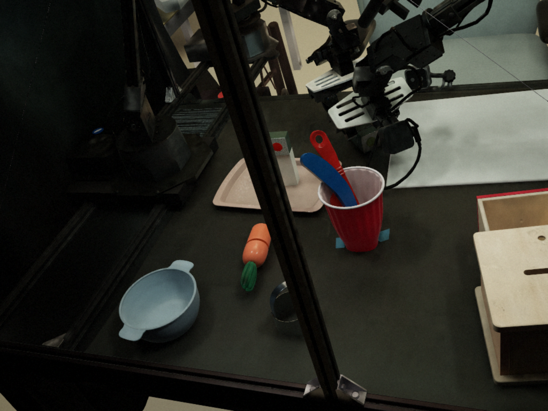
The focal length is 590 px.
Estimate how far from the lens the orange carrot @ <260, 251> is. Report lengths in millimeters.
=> 927 millimetres
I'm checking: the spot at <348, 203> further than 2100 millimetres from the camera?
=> No
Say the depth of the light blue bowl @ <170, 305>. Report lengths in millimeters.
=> 927 millimetres
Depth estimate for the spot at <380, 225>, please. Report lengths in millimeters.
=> 896 millimetres
